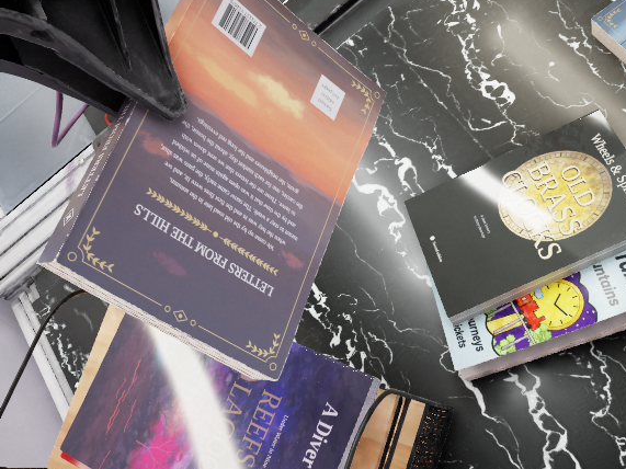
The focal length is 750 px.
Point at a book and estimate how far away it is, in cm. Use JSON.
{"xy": [191, 209], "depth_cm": 41.0}
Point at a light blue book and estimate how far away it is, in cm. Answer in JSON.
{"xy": [525, 330], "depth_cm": 68.0}
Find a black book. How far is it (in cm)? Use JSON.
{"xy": [518, 241], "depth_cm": 71.0}
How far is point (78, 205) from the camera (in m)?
0.372
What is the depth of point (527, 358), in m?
0.701
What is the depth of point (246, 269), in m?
0.429
